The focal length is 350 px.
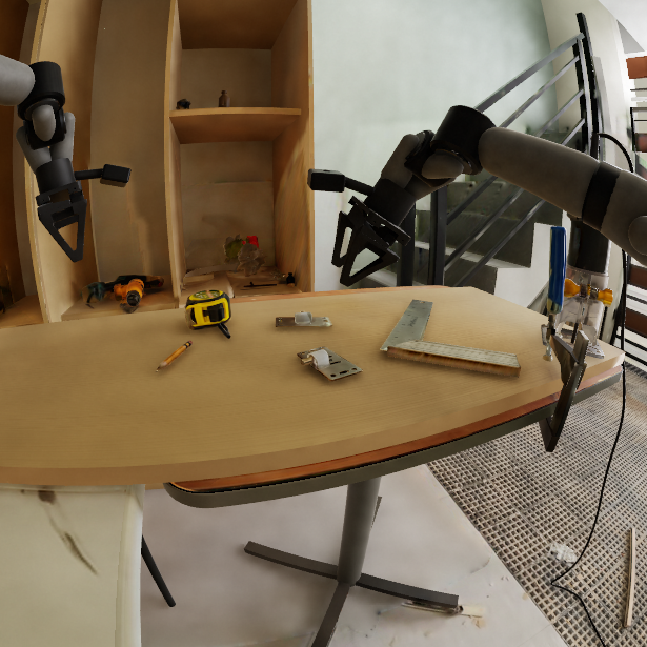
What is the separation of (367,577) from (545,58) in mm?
2403

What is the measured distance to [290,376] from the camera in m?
0.339

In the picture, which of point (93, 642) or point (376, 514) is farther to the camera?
point (376, 514)

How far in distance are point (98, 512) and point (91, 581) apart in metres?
0.058

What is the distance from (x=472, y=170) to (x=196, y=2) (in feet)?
3.500

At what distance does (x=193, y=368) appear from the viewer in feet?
1.138

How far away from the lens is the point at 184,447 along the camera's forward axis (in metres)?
0.227

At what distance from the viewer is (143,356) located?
1.215 feet

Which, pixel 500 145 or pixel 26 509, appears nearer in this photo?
pixel 26 509

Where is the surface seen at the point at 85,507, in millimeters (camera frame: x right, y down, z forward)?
(-164, 130, 179)

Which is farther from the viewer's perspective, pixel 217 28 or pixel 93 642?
pixel 217 28

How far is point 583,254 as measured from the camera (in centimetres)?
36.0

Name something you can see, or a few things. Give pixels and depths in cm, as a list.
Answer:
- steel try square (404,330): 44.7 cm
- table (269,485): 22.2 cm
- metal plate (325,361): 34.6 cm
- yellow tape measure (215,314): 45.4 cm
- blue handled bar clamp (554,303): 35.1 cm

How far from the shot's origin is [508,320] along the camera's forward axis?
51.7cm

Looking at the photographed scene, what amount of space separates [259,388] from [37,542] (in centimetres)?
23.1

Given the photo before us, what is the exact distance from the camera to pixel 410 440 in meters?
0.271

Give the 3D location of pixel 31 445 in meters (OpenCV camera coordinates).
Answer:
(-0.234, 0.099, 0.197)

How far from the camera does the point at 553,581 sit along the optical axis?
654 millimetres
